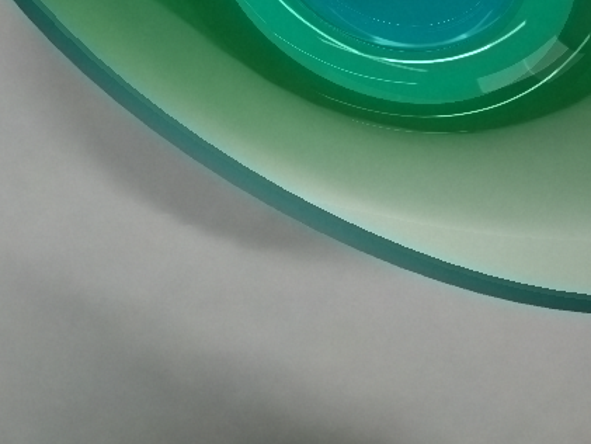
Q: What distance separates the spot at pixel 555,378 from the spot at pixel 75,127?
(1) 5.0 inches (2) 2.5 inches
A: (1) 5.0 inches
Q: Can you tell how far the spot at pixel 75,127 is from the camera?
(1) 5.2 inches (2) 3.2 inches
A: (1) 5.2 inches
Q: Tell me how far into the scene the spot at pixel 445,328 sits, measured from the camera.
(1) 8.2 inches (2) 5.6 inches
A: (2) 5.6 inches
